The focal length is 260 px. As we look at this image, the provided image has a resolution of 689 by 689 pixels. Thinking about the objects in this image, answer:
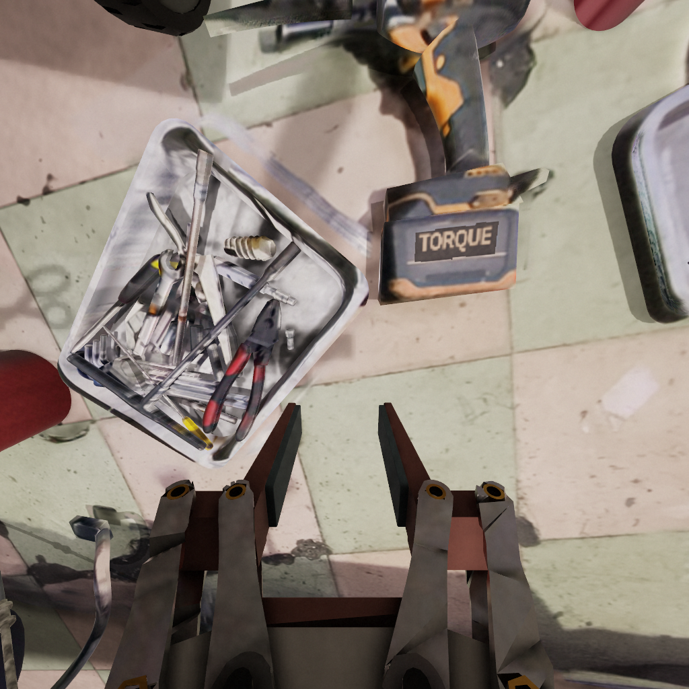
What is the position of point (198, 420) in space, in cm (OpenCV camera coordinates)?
(-21.1, 11.0, 36.8)

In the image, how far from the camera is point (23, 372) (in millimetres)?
334

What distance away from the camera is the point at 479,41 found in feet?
0.692

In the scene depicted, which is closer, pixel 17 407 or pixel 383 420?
pixel 383 420

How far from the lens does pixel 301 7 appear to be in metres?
0.189

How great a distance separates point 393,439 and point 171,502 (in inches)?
3.31

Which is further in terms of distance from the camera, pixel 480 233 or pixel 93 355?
pixel 93 355

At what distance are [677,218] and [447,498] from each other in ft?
1.281

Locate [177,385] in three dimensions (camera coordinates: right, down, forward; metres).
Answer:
(-0.211, 0.053, 0.324)

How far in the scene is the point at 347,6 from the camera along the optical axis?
0.633 ft

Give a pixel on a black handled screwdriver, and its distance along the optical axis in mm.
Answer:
(146, 278), 292 mm

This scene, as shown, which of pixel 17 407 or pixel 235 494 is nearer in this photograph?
pixel 235 494

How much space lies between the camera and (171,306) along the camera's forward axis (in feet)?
1.042

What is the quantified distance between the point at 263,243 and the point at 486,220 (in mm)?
218

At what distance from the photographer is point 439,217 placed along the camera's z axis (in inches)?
8.69

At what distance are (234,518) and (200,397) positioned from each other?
296 millimetres

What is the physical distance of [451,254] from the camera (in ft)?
0.746

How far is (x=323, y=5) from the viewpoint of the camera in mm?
190

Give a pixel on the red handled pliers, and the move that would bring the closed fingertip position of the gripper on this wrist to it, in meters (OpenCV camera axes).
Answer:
(266,321), offset (-0.091, -0.071, 0.154)
